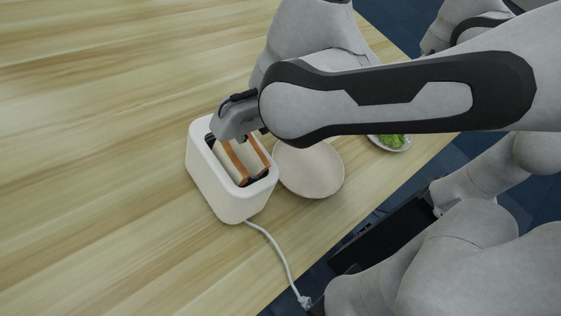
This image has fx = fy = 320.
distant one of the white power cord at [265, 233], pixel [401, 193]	pixel [401, 193]
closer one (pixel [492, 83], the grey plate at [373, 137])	pixel [492, 83]
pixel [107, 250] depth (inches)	25.6
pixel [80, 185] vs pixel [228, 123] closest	pixel [228, 123]
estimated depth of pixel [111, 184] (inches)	28.7
